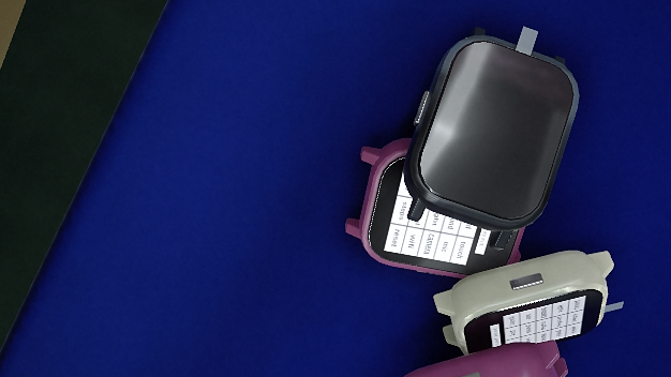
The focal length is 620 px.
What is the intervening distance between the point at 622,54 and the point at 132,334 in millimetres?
188

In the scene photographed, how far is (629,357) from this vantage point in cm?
22.1

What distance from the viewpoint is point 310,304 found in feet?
0.712

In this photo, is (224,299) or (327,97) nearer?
(327,97)

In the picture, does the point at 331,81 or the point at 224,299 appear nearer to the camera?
the point at 331,81

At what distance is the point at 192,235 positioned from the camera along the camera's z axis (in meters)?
0.209

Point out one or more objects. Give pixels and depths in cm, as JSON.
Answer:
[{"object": "cream watch", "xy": [577, 307], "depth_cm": 18.5}]

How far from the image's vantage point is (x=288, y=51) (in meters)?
0.186

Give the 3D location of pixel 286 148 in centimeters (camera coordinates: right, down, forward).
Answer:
(-1.5, -1.3, 19.7)

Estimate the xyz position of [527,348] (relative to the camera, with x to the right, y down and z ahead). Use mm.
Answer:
(59, 49, 188)

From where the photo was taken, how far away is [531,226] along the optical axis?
0.204 meters

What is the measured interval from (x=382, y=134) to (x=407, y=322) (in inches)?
2.76

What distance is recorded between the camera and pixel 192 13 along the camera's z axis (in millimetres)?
183

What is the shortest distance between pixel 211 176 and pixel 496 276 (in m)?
0.095

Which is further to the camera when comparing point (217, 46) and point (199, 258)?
point (199, 258)

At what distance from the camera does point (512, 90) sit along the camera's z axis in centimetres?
16.9

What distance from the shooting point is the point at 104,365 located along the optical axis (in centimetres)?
22.8

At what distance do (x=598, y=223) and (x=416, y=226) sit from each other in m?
0.064
